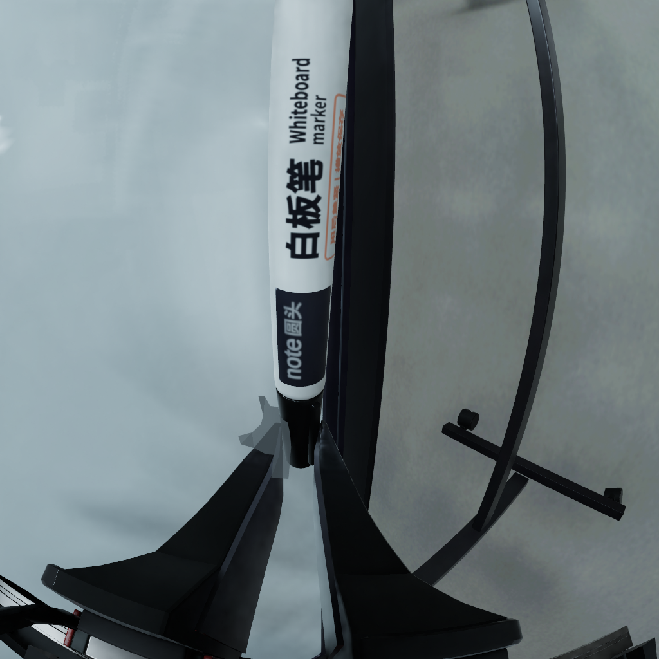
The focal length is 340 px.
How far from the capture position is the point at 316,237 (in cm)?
6.8

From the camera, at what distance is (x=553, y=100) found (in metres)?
0.292

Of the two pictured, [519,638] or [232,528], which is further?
[232,528]

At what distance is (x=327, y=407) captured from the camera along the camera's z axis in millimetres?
176

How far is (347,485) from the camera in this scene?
3.02 inches

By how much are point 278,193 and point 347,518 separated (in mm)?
70

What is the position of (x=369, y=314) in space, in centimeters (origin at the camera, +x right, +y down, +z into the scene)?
(1.8, -0.7, 15.0)

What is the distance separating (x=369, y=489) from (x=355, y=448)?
24 mm

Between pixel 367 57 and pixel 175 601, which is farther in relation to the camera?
pixel 367 57

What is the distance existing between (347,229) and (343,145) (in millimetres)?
40

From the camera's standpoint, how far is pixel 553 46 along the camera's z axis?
274 mm

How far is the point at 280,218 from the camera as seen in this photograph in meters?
0.066

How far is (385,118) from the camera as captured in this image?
11.7 cm

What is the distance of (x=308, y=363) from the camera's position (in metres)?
0.086

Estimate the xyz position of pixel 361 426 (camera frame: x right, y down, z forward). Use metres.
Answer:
(0.016, 0.050, 0.169)

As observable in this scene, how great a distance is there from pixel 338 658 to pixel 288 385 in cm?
7.0

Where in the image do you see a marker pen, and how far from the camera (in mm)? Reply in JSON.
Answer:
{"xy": [301, 222], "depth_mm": 65}

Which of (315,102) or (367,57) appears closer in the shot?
(315,102)
